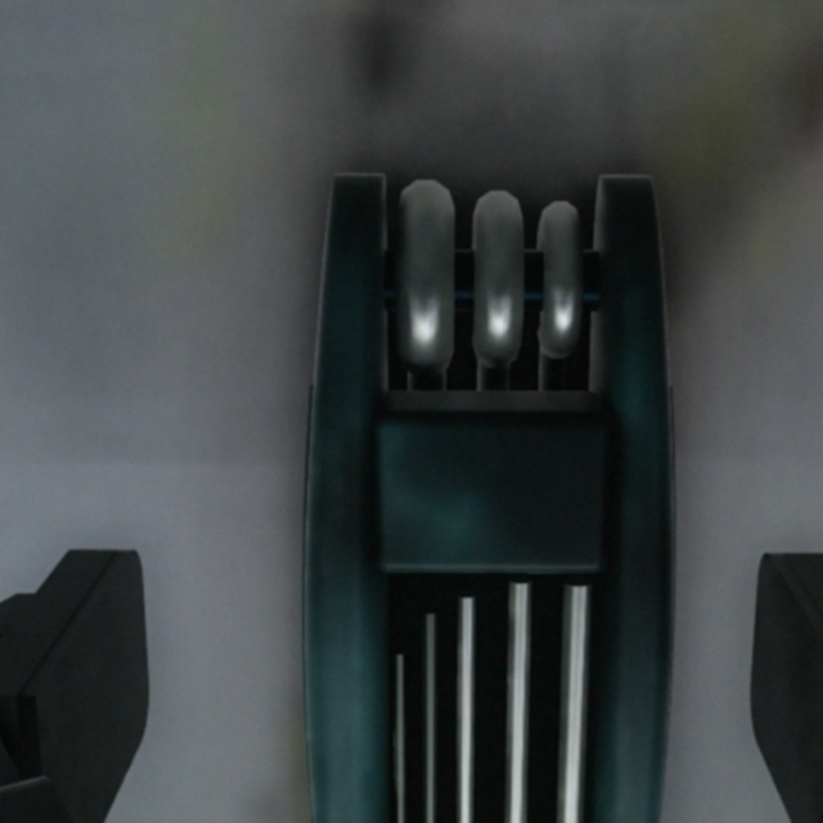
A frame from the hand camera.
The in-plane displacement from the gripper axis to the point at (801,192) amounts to 4.1 centimeters to the right and 4.6 centimeters up.
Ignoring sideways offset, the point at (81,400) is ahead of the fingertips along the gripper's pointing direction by 2.2 centimeters.
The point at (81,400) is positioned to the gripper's left.
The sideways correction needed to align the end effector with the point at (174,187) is 3.2 centimeters to the left.
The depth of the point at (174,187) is 16.1 centimeters.
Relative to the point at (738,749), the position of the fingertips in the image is higher.
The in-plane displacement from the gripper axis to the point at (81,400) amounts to 4.5 centimeters to the left and 2.1 centimeters up.
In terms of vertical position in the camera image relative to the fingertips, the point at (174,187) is further up.
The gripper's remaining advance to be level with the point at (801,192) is 2.3 centimeters.
